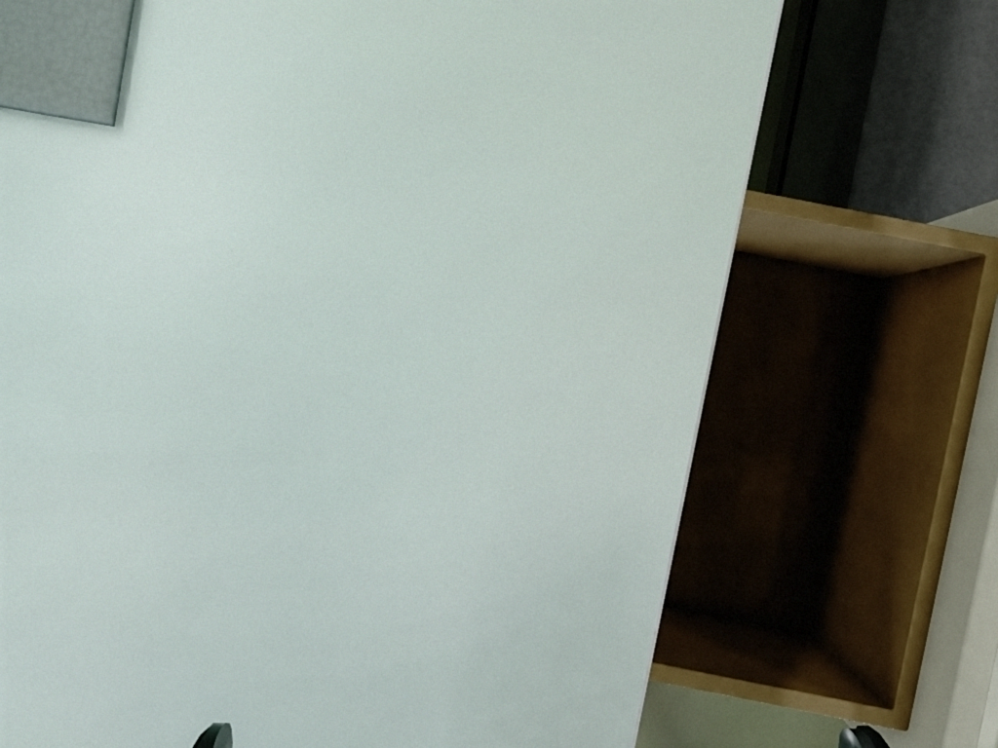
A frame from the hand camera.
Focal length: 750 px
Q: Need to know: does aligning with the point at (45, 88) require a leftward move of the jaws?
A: Yes.
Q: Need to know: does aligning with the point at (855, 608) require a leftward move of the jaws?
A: No.
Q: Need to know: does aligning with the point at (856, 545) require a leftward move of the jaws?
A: No.
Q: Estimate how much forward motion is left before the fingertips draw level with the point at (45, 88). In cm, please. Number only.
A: 10.5
